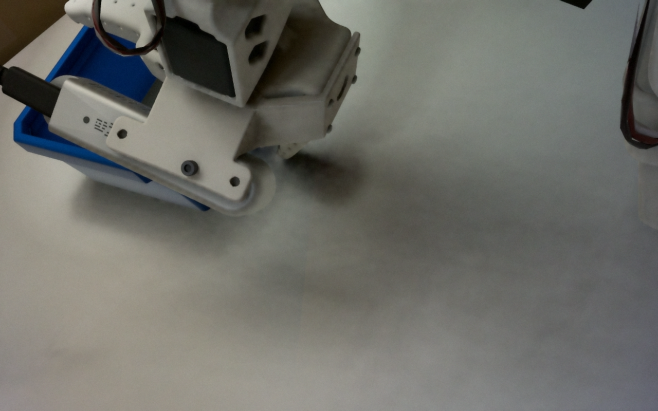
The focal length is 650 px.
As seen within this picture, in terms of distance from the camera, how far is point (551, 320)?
9.42 inches

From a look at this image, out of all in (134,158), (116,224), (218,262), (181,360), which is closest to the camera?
(134,158)

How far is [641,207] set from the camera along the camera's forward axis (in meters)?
0.204

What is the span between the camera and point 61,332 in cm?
33.1

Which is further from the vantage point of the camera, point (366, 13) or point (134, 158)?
point (366, 13)

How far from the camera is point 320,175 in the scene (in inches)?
12.48

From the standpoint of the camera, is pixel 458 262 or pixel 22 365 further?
pixel 22 365

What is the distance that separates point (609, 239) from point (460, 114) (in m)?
0.092

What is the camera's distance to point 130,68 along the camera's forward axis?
38.8 cm

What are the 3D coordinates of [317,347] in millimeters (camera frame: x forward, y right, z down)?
(271, -5, 59)

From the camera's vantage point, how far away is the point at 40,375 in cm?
32.2

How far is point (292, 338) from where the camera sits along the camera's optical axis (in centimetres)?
27.8

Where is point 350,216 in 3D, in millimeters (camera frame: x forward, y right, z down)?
(298, 10, 5)

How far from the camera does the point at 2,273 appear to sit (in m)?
0.372

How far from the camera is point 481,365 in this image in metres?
0.241

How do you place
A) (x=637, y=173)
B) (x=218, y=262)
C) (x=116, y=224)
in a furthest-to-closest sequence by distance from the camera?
(x=116, y=224), (x=218, y=262), (x=637, y=173)

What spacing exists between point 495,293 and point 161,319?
0.158 meters

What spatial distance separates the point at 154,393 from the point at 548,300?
17.4 centimetres

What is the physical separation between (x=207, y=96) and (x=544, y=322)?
0.148 metres

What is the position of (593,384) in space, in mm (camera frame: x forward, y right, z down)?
(223, 91, 62)

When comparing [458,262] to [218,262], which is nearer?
[458,262]

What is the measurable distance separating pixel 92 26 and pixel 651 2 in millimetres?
222

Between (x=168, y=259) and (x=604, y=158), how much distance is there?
0.209m
